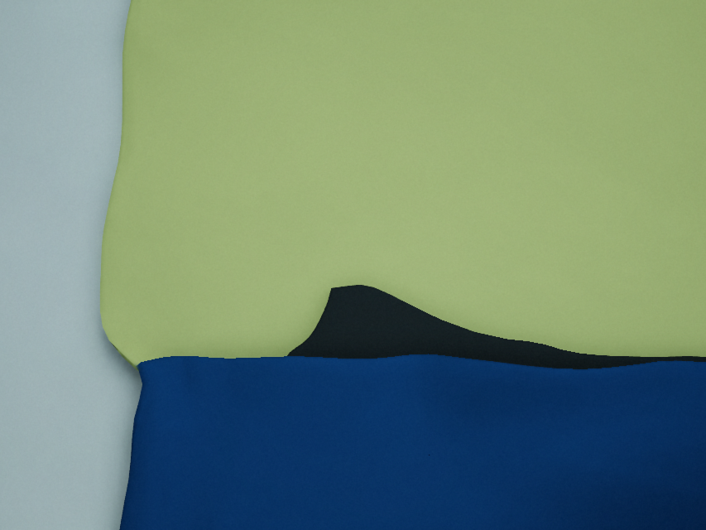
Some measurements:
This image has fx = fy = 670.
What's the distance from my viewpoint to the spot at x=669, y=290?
23.5 cm
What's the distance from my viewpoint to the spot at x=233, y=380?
20.1 cm
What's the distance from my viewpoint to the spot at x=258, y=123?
25.0 cm
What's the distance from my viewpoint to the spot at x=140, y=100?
25.0 cm
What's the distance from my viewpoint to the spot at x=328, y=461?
19.3 cm
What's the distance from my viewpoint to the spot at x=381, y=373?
20.4 cm
